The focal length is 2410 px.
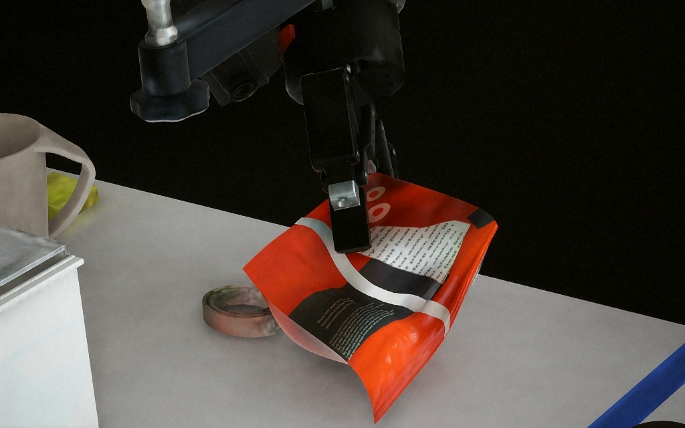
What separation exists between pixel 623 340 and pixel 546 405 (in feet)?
0.29

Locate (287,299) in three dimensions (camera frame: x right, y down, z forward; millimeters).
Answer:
(-32, 51, 1421)

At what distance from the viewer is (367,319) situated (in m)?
1.39

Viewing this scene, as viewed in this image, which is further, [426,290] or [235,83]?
[235,83]

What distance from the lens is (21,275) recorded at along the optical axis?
135.6 centimetres

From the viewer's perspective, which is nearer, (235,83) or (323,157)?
(323,157)

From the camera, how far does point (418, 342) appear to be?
1.38 m

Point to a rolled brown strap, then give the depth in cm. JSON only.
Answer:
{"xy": [254, 327], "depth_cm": 148.8}

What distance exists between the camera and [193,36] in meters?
1.18

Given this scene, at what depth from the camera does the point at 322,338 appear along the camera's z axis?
139.8 cm

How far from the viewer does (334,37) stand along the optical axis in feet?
4.81

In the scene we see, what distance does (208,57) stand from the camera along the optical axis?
46.89 inches

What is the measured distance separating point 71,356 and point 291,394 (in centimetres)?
15.0

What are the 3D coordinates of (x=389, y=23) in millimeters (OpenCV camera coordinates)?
(29, -118, 1485)

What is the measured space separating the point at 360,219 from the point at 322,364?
9.8cm

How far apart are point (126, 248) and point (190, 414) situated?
237 mm

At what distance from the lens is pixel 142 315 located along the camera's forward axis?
60.27 inches
